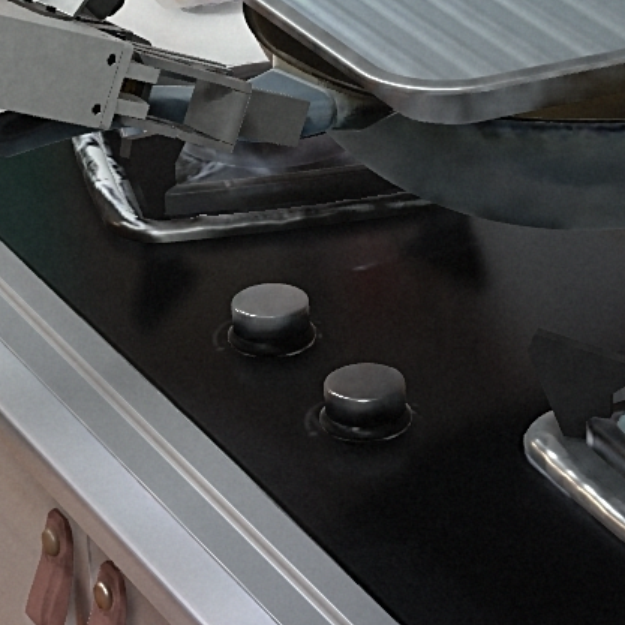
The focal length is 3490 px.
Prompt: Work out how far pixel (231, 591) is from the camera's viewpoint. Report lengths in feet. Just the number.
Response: 5.4

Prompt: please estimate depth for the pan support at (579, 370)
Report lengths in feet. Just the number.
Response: 5.7

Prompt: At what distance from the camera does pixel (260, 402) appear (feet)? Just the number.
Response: 5.9

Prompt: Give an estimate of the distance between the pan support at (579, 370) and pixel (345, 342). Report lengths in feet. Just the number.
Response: 0.6

